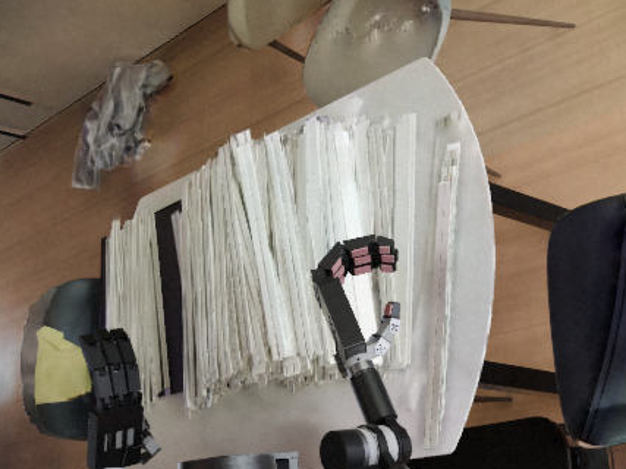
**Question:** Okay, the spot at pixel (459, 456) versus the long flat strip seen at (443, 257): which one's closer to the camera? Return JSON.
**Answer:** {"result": "long flat strip seen at (443, 257)"}

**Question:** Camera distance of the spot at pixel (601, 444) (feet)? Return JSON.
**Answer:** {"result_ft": 6}

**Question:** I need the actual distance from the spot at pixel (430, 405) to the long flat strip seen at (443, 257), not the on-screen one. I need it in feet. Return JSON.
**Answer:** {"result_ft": 1}

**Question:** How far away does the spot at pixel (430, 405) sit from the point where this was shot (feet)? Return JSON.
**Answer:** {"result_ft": 6}

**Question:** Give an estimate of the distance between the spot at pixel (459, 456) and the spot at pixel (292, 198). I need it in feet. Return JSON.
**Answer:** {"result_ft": 2}

